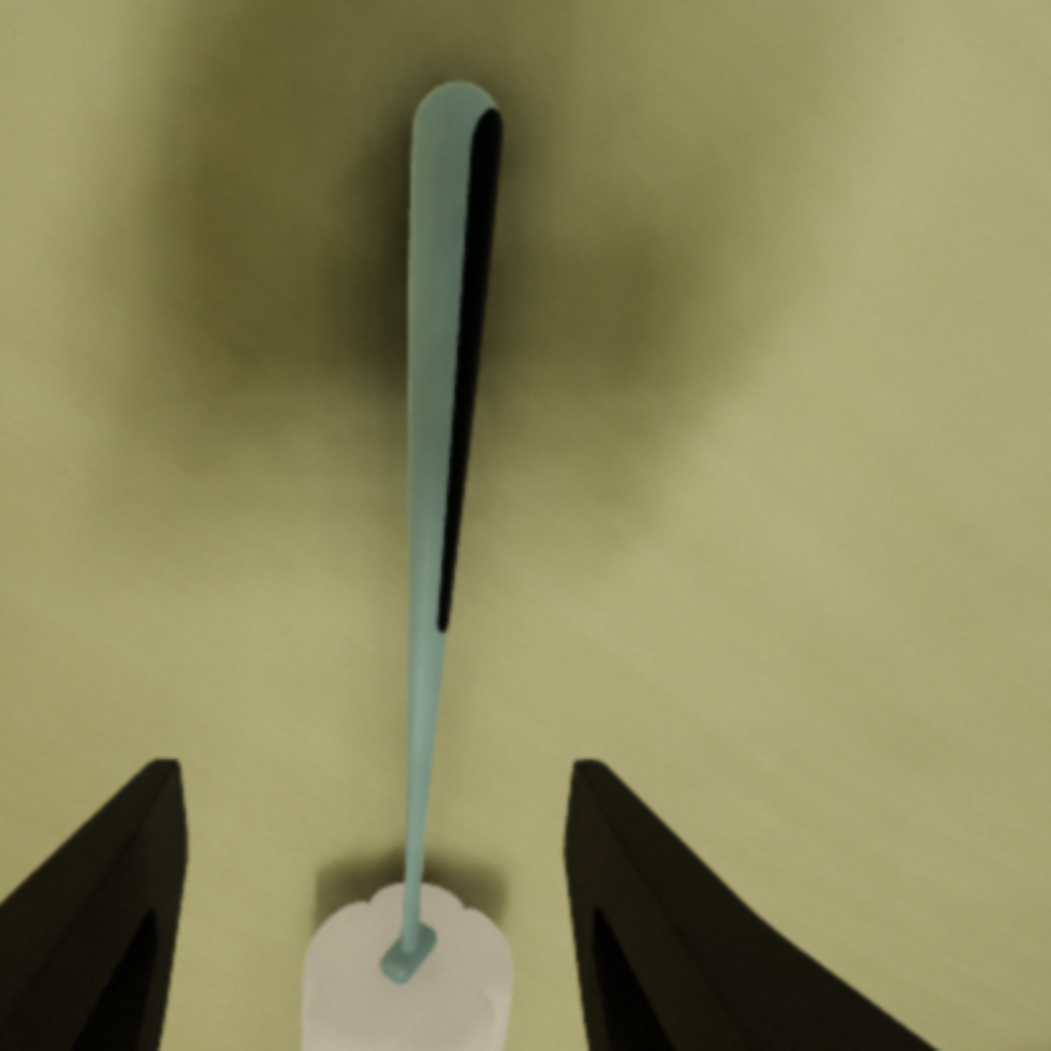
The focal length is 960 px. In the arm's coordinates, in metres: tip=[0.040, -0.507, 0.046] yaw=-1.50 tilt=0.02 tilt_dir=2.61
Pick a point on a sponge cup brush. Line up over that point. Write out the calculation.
Sponge cup brush: at (375, 985)
Spot straight below the gripper: (386, 461)
Error right in the image ≈ 0.000 m
Error up in the image ≈ -0.110 m
Image right, in the arm's axes = (cos(yaw), sin(yaw)) = (cos(-1.50), sin(-1.50)) = (0.071, -0.997)
Image up, in the arm's axes = (-sin(yaw), cos(yaw)) = (0.997, 0.071)
Move = error right * image right + error up * image up = 0.000 * (0.071, -0.997) + (-0.110) * (0.997, 0.071) = (-0.110, -0.008) m
Target = tip + move = (0.040, -0.507) + (-0.110, -0.008) = (-0.070, -0.515) m
Length of the move = sqrt((-0.110)^2 + (-0.008)^2) = 0.110 m
Lined up before moving (within 0.02 m)? 0.110 >= 0.02, so no
